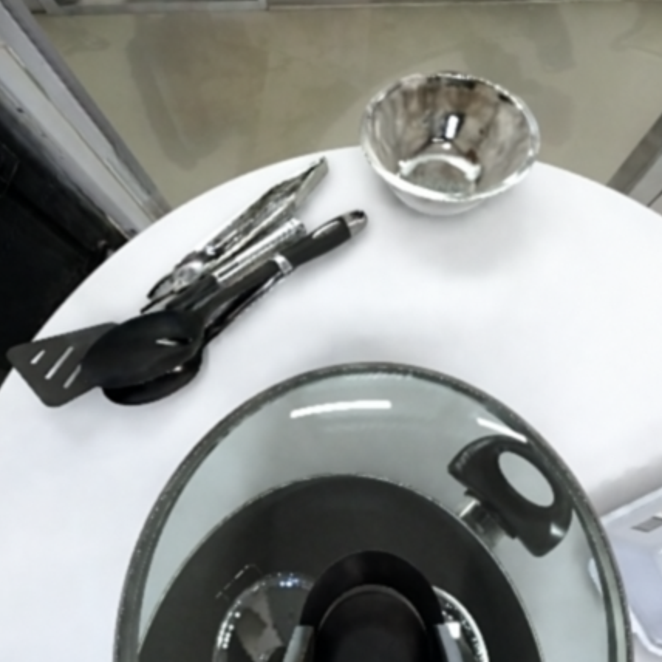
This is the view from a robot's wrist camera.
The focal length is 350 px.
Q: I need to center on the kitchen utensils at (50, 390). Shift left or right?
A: Left.
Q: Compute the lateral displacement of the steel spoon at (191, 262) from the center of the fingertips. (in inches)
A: That's 8.1 inches to the left.
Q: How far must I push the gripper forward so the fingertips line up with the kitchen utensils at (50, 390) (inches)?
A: The kitchen utensils at (50, 390): 7.2 inches.
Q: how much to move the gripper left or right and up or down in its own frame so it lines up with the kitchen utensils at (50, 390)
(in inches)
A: Move 11.7 inches to the left and 3.7 inches up.
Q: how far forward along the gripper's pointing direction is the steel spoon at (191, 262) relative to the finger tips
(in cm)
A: The steel spoon at (191, 262): 24.9 centimetres.
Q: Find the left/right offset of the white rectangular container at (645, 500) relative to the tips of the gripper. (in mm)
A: Best guess: 243 millimetres to the right.
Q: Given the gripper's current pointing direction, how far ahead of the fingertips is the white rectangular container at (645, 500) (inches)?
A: About 6.9 inches, forward only.
